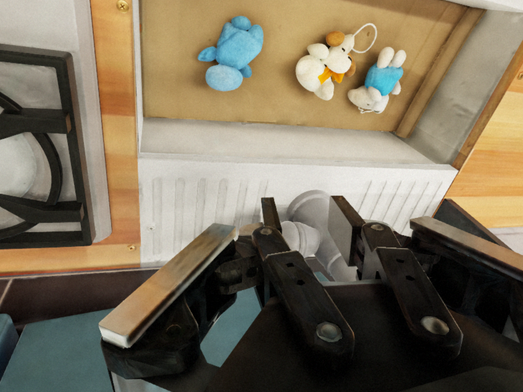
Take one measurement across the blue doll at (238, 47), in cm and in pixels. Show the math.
Real size ≈ 6.8 cm
Edges: (208, 84), (258, 25)
Apparent size = √((258 - 208)² + (84 - 25)²) = 77 px
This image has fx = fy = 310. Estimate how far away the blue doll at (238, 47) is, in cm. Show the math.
Depth = focal length × real size / apparent size = 310 × 6.8 / 77 = 27.4 cm
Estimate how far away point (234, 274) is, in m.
0.12
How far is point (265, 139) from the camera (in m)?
0.33
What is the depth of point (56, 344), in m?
0.20
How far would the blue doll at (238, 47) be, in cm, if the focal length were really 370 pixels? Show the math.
Depth = focal length × real size / apparent size = 370 × 6.8 / 77 = 32.7 cm
